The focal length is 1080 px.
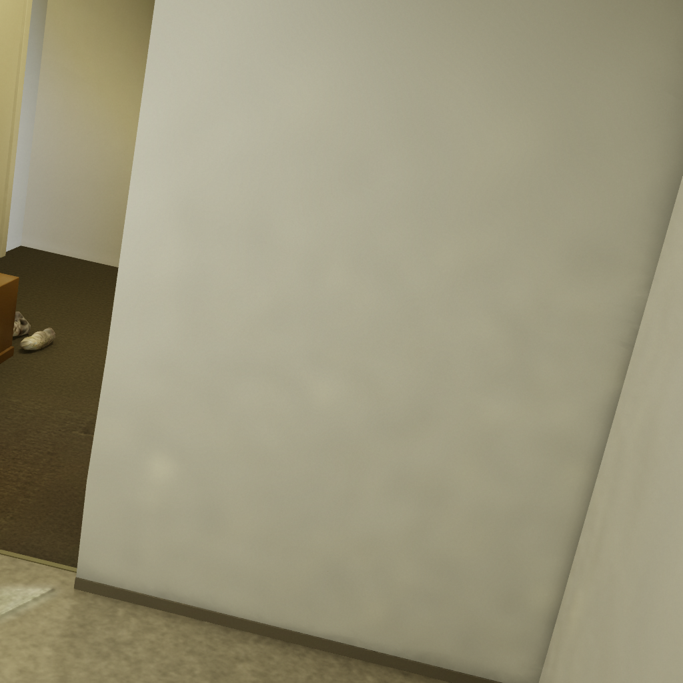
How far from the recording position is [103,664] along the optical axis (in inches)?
115.21

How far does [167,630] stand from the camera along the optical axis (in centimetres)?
313.8

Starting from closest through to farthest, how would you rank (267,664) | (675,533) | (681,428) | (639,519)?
(675,533) < (681,428) < (639,519) < (267,664)

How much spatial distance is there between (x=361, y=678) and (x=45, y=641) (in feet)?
2.931

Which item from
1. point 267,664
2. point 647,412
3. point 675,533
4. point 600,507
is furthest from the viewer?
point 267,664

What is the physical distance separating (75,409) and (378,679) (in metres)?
2.017

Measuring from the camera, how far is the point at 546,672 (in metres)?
3.037

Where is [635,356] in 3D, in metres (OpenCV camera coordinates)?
(0.760, 0.039, 2.789)

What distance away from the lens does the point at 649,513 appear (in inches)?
89.09

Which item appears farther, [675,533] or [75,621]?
[75,621]

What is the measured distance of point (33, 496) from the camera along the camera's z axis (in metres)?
3.754

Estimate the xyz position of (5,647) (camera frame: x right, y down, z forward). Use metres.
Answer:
(-0.907, 0.828, 2.913)

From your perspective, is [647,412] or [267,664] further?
[267,664]

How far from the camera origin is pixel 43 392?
4667 mm

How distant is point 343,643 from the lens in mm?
3179

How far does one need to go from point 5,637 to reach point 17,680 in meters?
0.194

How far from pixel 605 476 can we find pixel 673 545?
0.816 metres

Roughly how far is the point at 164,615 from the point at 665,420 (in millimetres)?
1653

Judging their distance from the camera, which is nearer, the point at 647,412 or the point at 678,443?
the point at 678,443

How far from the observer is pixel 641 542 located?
2269 millimetres

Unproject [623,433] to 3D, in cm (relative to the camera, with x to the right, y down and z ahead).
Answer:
(71.1, 23.1, 272.1)

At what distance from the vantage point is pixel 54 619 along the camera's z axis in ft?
10.115

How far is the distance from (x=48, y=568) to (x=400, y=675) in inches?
44.41
